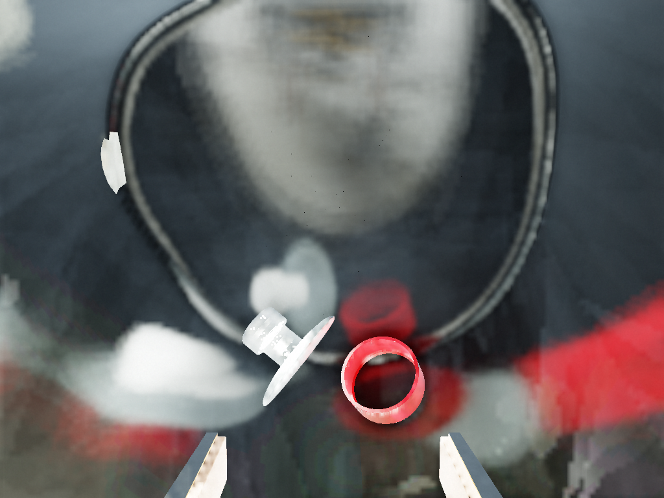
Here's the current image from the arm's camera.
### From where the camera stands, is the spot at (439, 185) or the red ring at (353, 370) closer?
spot at (439, 185)

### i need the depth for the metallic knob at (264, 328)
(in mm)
288

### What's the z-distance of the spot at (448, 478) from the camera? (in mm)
143

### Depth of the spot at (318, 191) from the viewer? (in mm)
257

